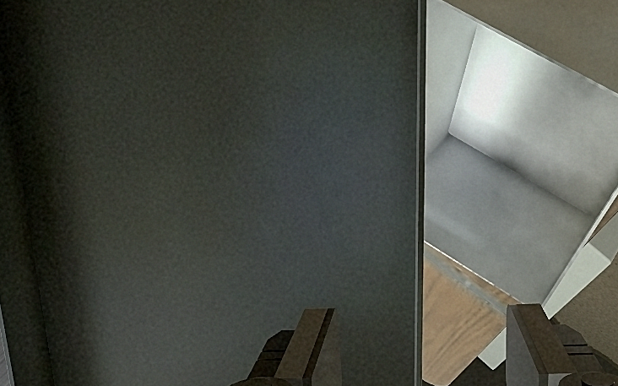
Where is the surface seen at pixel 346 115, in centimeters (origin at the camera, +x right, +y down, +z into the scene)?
(1.0, -2.1, 19.1)

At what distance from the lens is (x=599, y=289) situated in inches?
71.12

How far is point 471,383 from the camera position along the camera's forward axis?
1875 mm

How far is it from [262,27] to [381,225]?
61 millimetres

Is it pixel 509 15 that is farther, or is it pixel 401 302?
pixel 509 15

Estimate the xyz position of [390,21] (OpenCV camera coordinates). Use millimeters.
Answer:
(21, -44, 184)

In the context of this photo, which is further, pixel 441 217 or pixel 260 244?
pixel 441 217

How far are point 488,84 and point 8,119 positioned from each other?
0.27 m

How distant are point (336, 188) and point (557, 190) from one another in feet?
0.85

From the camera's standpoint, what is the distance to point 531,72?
1.216 ft

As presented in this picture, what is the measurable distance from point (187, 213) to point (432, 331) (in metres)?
0.48

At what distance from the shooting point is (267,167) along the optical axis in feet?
0.65

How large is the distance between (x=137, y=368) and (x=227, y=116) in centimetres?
8.2

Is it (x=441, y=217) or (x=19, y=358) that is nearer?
(x=19, y=358)

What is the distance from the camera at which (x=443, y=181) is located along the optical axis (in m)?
0.42

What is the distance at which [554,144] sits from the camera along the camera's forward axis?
15.46 inches

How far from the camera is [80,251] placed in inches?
8.25

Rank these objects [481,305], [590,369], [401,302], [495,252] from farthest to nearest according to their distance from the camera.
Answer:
1. [481,305]
2. [495,252]
3. [401,302]
4. [590,369]

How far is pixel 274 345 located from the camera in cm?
14.5

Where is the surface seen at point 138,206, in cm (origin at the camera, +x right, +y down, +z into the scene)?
(-4.7, 0.4, 20.4)

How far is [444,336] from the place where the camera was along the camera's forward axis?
0.63 metres

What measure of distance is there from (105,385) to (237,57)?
10.7cm

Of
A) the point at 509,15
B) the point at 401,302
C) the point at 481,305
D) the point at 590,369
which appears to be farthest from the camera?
the point at 481,305
